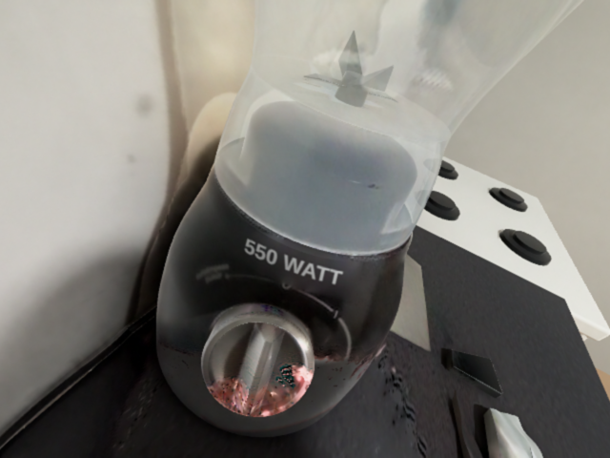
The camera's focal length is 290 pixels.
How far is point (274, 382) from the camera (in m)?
0.134
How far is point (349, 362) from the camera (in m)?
0.159
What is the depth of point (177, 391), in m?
0.200
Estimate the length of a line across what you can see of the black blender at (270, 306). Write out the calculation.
True size ≈ 13.3 cm
Edges: (167, 254), (373, 359)
Size in pixels = √((373 − 167)² + (359 − 254)²) = 231 px
